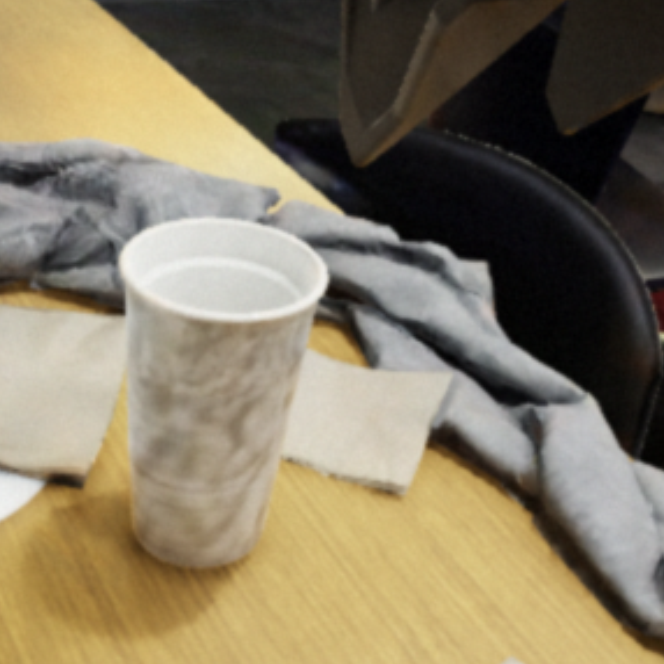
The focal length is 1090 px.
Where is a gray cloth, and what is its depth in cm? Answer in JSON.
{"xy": [35, 210], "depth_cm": 74.5}
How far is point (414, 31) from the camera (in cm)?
20.4
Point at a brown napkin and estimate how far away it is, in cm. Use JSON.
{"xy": [66, 395], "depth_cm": 61.0}
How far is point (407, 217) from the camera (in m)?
1.02
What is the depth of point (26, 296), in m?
0.71
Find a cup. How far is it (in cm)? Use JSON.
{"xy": [191, 293], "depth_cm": 51.5}
